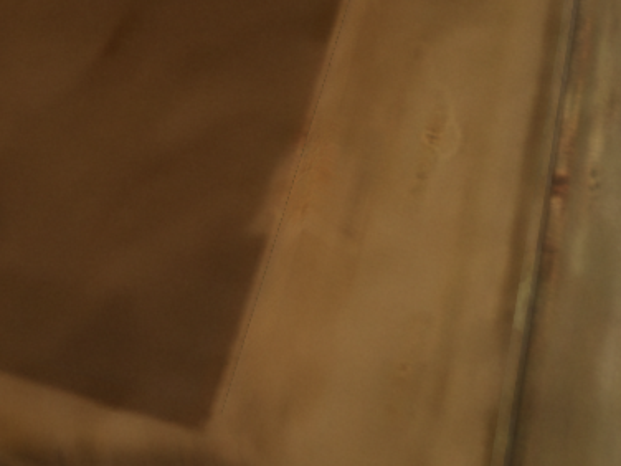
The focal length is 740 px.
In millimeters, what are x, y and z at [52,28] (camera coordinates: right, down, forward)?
(-122, -96, 347)

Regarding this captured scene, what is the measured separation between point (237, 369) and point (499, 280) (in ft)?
0.343

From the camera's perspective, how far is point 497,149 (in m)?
0.308

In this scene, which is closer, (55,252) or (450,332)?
(450,332)

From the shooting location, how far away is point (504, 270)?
11.25 inches

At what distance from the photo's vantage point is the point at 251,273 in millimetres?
294

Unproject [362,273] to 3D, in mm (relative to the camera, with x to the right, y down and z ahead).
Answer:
(20, 15, 284)

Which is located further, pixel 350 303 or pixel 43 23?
pixel 43 23

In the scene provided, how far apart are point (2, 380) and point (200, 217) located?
3.88 inches

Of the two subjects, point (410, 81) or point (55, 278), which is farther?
point (410, 81)

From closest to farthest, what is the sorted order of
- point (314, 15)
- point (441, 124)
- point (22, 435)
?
point (22, 435) → point (441, 124) → point (314, 15)

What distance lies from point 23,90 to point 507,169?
0.705ft

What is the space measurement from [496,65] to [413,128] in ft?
0.163

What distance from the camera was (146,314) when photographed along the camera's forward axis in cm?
28.7

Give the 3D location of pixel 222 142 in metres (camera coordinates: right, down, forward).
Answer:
(-0.038, -0.039, 0.319)

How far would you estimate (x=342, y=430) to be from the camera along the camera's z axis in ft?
0.852

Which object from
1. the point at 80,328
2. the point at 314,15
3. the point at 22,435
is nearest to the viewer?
the point at 22,435

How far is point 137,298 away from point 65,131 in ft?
0.287

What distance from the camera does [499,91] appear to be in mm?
320

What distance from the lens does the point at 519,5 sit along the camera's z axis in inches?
13.38

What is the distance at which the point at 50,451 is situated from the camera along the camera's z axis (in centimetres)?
25.8

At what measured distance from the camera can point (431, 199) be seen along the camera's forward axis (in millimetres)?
299

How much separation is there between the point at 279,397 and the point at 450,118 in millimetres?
136
